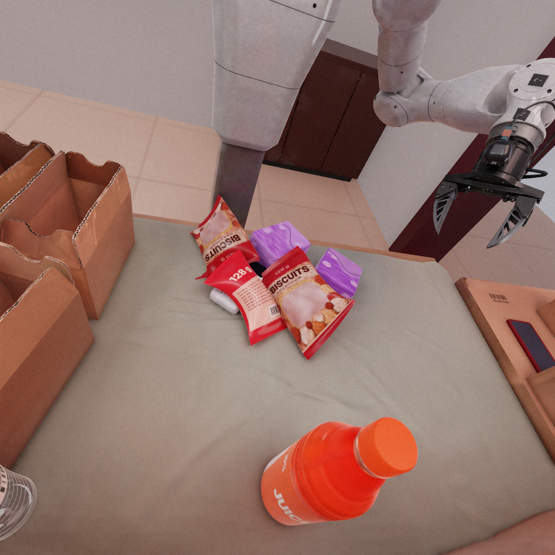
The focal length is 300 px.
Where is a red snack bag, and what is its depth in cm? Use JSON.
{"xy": [309, 323], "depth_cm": 60.5}
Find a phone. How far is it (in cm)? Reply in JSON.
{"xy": [527, 334], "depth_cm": 80.3}
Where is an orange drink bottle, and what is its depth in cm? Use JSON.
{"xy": [337, 483], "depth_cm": 28.4}
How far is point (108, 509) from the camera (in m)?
0.393
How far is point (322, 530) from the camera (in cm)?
44.3
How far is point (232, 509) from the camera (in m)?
0.428
